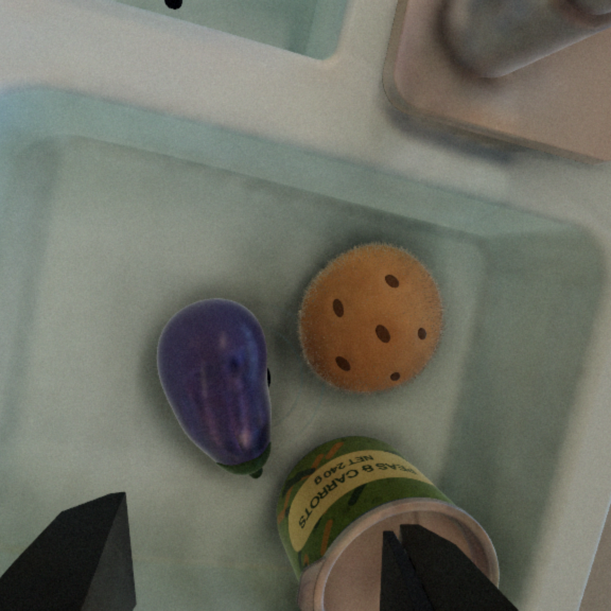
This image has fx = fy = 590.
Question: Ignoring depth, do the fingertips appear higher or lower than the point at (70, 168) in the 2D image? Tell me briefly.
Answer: In the 2D image, the fingertips appear lower than the point at (70, 168).

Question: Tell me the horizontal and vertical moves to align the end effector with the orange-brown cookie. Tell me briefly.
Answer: Just 37 mm to the right and 31 mm up.

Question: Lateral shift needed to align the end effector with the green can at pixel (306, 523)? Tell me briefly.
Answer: 14 mm to the right, approximately.

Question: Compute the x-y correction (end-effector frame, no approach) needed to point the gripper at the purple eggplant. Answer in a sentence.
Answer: That's 15 mm to the left and 6 mm up.

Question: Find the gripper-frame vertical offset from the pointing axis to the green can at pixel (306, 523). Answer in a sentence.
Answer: The up/down move of the end effector in its own frame that lines it up with the green can at pixel (306, 523) is 47 mm down.

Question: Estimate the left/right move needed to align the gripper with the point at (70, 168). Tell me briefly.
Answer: Close to 69 mm to the left.

